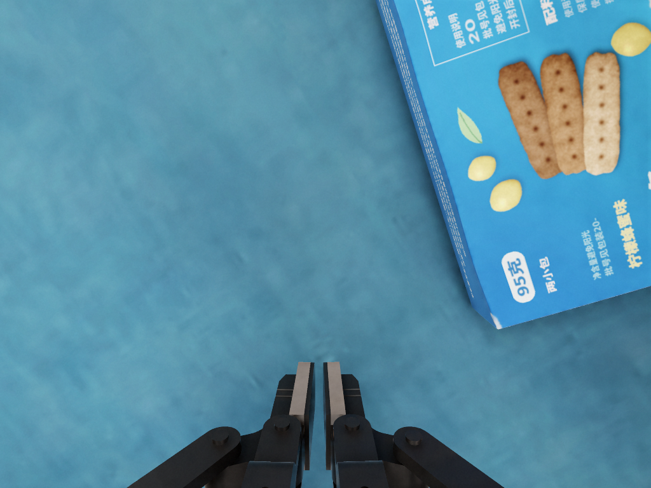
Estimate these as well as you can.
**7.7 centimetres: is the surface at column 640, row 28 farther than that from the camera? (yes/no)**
Yes

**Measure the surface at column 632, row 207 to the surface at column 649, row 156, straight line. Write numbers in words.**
Two centimetres

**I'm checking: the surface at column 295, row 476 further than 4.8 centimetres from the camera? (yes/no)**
Yes

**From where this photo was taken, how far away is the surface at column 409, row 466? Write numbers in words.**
Twelve centimetres

